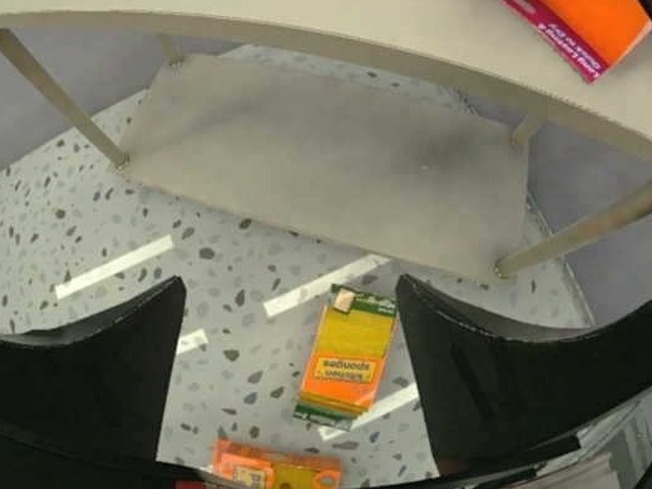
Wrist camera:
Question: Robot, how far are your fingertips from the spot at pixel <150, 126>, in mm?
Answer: Around 381 millimetres

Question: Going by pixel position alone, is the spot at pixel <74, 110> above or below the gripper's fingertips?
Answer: Above

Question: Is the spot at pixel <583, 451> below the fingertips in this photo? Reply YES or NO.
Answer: YES

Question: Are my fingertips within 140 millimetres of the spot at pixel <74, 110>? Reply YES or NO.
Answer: NO

